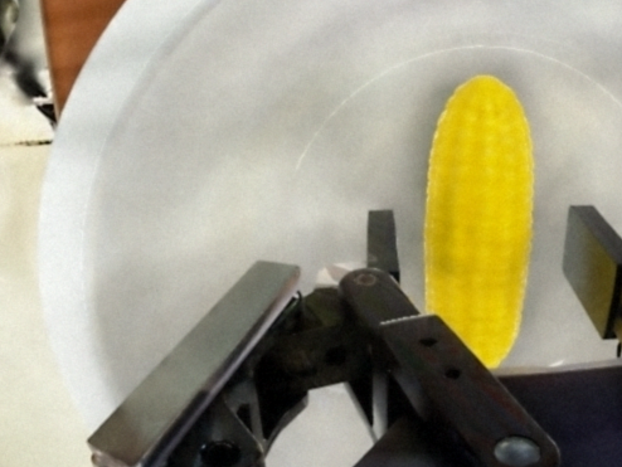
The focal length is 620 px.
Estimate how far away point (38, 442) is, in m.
1.176
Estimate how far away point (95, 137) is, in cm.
10.7
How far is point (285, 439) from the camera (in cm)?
17.0
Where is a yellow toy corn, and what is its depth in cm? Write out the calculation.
Pixel: (495, 272)
Opposite edges: (425, 219), (532, 222)
Size in the image = √((532 - 425)² + (222 - 219)²) = 107 px
Physical size ≈ 2.9 cm
Distance = focal length × physical size / size in the image = 620 × 2.9 / 107 = 16.8 cm
